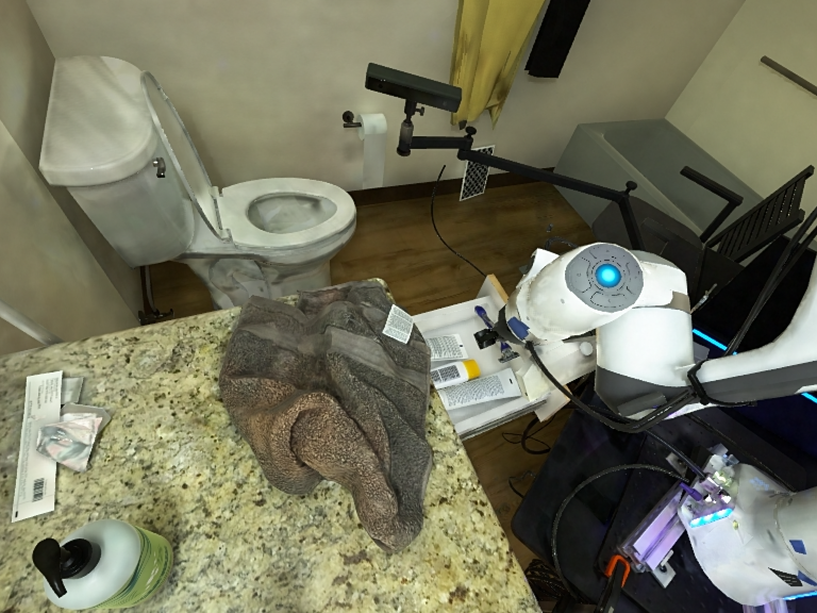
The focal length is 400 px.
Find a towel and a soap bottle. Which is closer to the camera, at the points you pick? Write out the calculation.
Towel: at (301, 383), depth ≈ 57.1 cm
Soap bottle: at (143, 553), depth ≈ 36.8 cm
Depths: 36.8 < 57.1
Closer: soap bottle
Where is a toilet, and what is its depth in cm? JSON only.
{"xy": [99, 97], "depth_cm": 93.8}
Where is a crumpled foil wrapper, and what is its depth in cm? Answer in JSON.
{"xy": [76, 451], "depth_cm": 47.3}
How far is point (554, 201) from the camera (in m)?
2.47
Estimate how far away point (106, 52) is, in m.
1.19
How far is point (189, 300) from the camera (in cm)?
156.4
